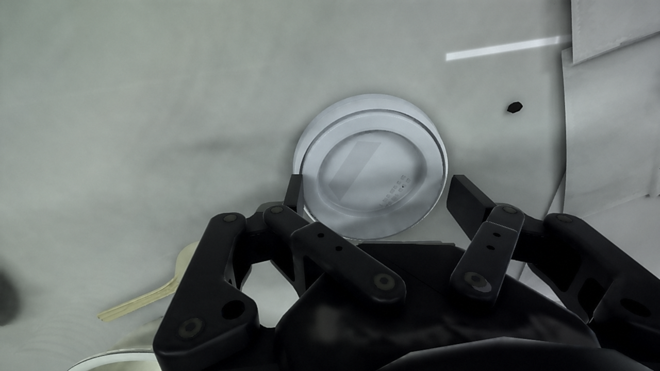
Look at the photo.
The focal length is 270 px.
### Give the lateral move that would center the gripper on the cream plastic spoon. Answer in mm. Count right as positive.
-198

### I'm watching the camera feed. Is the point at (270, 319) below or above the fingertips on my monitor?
below

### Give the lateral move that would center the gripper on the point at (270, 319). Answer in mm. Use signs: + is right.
-79

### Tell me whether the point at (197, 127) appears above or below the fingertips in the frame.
above

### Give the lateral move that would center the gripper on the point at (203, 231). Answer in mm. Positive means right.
-118

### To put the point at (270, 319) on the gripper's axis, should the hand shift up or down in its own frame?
down

